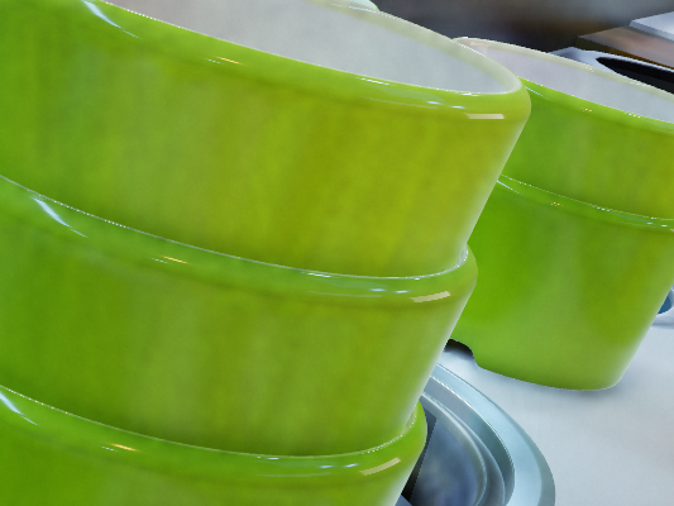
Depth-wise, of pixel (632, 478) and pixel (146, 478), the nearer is pixel (146, 478).
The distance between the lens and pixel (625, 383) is 66 centimeters.
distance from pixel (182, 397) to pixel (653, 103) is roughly 43 centimeters
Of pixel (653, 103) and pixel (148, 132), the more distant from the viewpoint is pixel (653, 103).
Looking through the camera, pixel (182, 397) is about 29 centimeters away.
